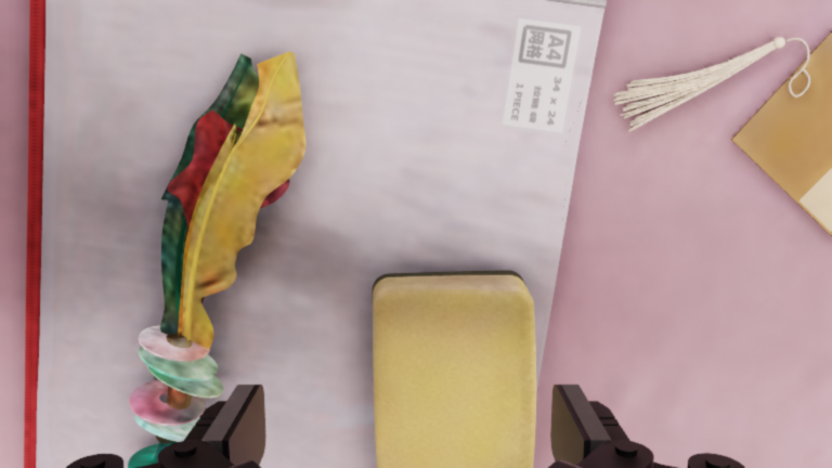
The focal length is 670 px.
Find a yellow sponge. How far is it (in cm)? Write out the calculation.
Location: (454, 346)
Opposite edges: (373, 370), (536, 368)
Size in the image = sqrt((536 - 373)^2 + (370 - 368)^2) = 163 px
Physical size: about 7.0 cm
Depth = focal length * physical size / size in the image = 670 * 7.0 / 163 = 28.8 cm
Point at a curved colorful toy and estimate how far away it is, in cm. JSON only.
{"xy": [224, 176], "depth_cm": 27.6}
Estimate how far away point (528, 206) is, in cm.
30.9
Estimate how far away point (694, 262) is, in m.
0.318
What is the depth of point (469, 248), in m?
0.313
